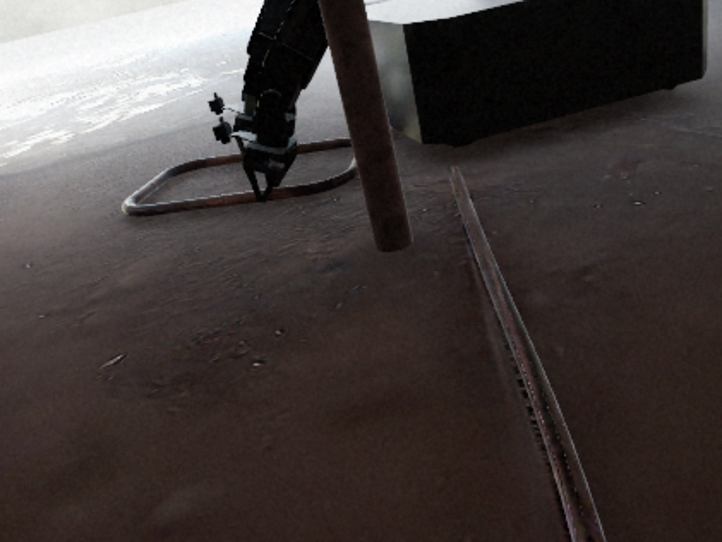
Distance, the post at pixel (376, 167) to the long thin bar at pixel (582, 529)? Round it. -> about 58 cm
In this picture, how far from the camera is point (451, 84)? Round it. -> about 120 cm
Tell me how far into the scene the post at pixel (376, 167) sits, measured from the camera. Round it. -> about 93 cm
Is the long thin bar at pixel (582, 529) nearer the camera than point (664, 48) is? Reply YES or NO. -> YES
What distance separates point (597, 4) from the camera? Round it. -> about 120 cm
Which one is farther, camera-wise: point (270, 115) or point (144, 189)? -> point (144, 189)
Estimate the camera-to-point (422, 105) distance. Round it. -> about 124 cm
